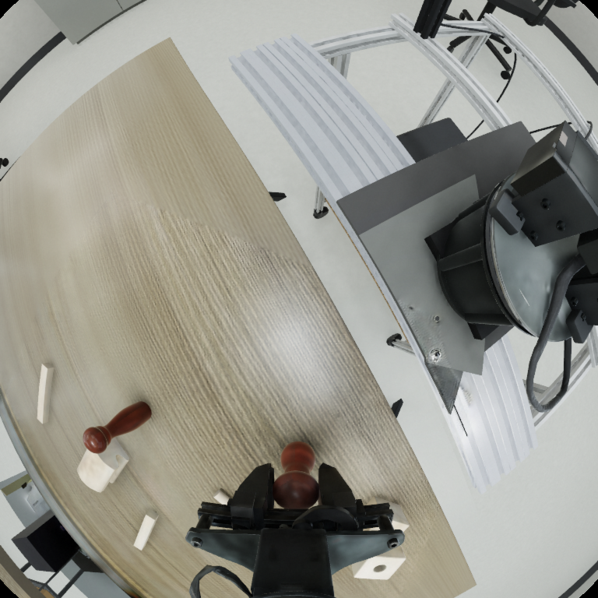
distance from fingertips to the wooden stick near column 44, row 416	26.4 cm
horizontal and vertical end effector correction for the wooden block near column 110, row 461	left by 15.6 cm, down by 2.0 cm
fingertip distance (the dark red wooden pin near column 133, row 416)	12.3 cm
jaw tip to the wooden square stick near column 145, row 532 distance	19.0 cm
the wooden block near column 110, row 461 along-axis offset from fingertips	1.6 cm
